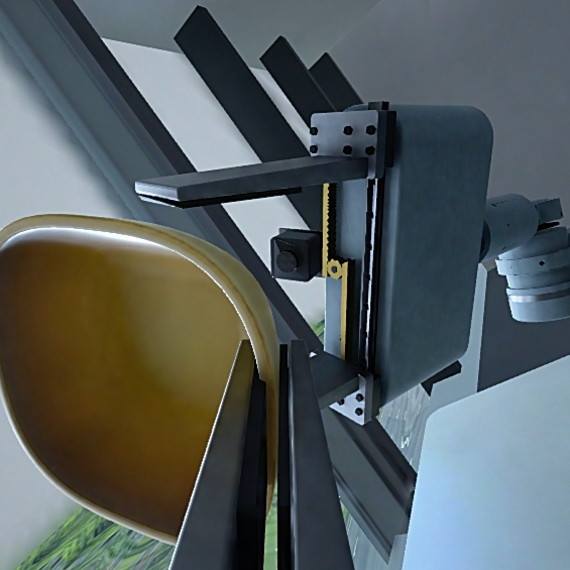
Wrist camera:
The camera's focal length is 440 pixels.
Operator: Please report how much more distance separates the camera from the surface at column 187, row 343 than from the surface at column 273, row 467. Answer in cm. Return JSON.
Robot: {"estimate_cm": 4.0}
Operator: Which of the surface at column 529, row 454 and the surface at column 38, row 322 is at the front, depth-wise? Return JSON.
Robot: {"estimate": "surface at column 38, row 322"}
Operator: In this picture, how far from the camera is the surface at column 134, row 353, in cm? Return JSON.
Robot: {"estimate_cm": 15.4}
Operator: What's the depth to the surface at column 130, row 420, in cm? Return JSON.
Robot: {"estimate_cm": 15.6}
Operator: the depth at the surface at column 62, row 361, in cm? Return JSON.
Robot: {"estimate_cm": 14.8}
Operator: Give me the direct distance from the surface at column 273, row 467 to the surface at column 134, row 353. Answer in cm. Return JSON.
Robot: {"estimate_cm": 7.3}
